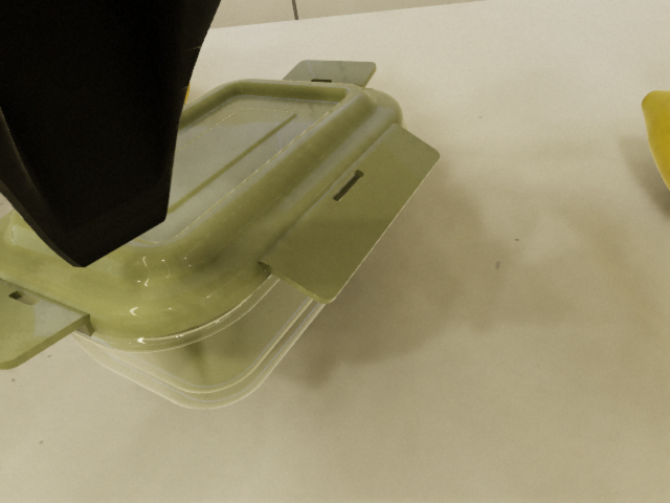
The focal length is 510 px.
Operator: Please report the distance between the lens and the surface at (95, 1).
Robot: 7.1 cm
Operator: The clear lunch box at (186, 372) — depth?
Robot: 13.8 cm
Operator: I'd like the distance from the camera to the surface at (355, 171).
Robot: 15.5 cm
